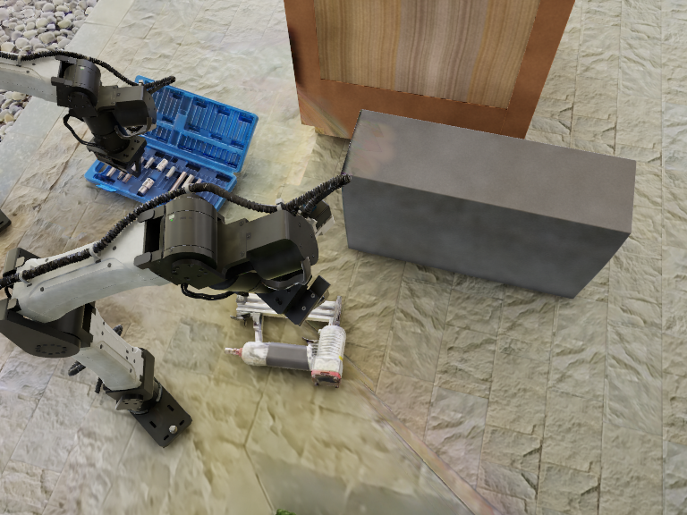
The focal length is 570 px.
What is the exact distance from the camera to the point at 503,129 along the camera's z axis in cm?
114.1

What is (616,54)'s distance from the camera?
4.704 feet

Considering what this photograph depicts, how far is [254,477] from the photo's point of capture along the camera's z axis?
0.99m

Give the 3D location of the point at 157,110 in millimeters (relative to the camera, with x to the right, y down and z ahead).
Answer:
(-426, -338, 1317)

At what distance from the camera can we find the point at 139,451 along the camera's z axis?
101.5 centimetres

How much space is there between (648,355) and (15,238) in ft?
4.28

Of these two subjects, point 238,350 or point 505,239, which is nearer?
point 505,239

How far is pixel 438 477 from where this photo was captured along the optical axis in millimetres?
976

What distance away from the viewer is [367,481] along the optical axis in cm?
97.8

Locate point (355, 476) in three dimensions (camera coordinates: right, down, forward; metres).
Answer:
(0.021, 0.375, 0.983)

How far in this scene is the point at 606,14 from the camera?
59.17 inches

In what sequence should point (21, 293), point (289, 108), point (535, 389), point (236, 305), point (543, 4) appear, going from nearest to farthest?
1. point (21, 293)
2. point (543, 4)
3. point (535, 389)
4. point (236, 305)
5. point (289, 108)

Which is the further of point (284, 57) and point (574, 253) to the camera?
point (284, 57)

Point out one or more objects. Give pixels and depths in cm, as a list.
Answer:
- dark grey box (487, 222): 94.5 cm
- nail gun (323, 351): 103.8 cm

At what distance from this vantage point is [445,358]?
1.07 metres

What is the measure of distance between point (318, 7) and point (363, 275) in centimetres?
50.8

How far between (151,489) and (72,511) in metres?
0.14

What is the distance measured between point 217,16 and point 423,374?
111.0 centimetres
